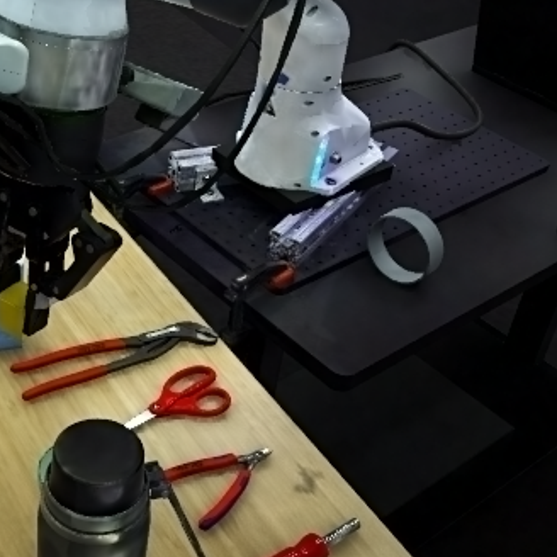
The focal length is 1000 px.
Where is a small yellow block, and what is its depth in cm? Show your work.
Position in the image: (14, 316)
Edge pixels: (10, 334), (12, 285)
Size in pixels = sqrt((12 - 10)^2 + (334 - 285)^2) = 49 px
Physical size: about 3.5 cm
Depth = focal length * physical size / size in pixels = 1000 * 3.5 / 49 = 71.4 cm
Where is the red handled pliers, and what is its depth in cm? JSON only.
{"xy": [146, 342], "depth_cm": 114.6}
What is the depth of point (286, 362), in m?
2.368
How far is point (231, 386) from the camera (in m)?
1.110
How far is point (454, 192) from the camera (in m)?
1.508
